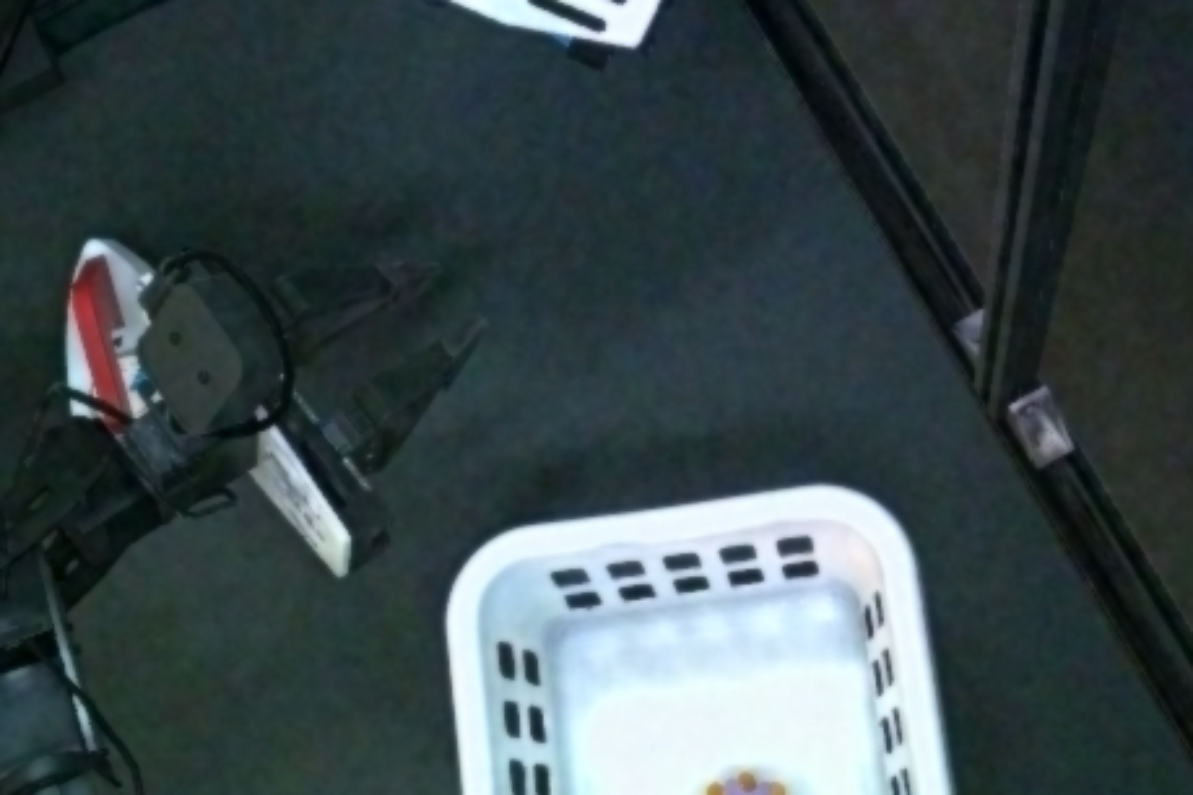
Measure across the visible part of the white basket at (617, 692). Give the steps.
Physical size: about 20.1 cm
Edges: (447, 639), (930, 639)
Apparent size = 930 - 447 = 483 px
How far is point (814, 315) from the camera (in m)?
1.076
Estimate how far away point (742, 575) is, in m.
1.039
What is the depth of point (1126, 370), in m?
0.831
